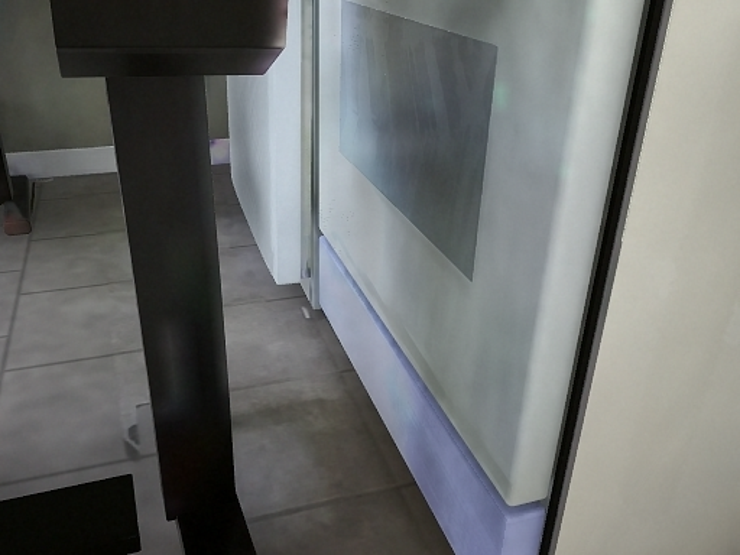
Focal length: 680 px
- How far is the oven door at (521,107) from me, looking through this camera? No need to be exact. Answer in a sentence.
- The camera is separated from the oven door at (521,107) by 56 cm.
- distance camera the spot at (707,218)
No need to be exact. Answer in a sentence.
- Judging by eye, the spot at (707,218) is 56 cm from the camera.
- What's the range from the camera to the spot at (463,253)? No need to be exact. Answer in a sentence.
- From where the picture was taken, the spot at (463,253) is about 69 cm away.
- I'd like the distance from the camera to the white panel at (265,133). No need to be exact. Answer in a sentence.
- Judging by eye, the white panel at (265,133) is 129 cm from the camera.
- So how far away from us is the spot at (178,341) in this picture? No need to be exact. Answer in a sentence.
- The spot at (178,341) is at a depth of 66 cm.
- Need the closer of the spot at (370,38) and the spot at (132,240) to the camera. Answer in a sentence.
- For the spot at (370,38) versus the spot at (132,240), closer to the camera is the spot at (132,240).
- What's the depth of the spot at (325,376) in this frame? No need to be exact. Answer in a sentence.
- The spot at (325,376) lies at roughly 123 cm from the camera.
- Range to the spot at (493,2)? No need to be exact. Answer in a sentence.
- Seen from the camera, the spot at (493,2) lies at a depth of 58 cm.
